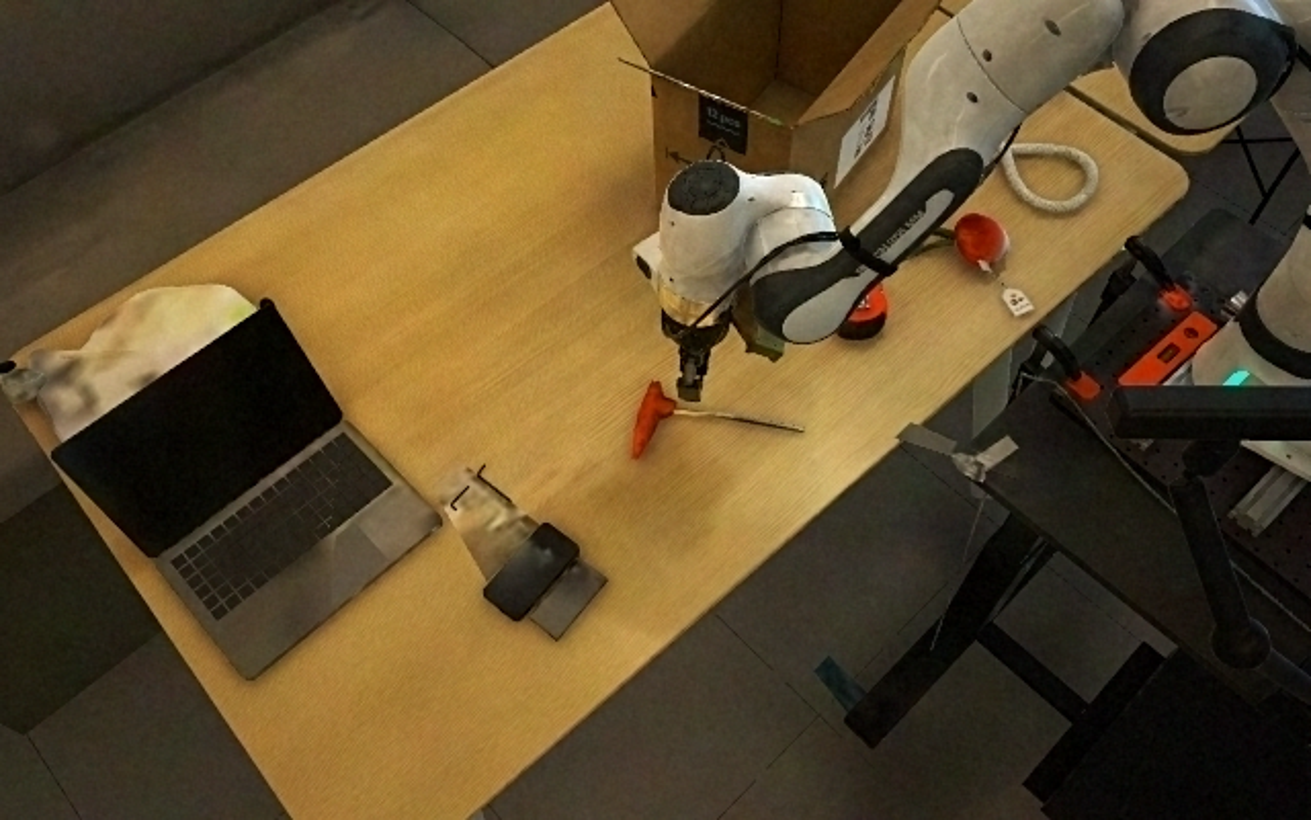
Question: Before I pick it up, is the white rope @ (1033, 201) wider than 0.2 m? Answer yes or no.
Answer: No.

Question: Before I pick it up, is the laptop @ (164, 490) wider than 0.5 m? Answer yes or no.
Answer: No.

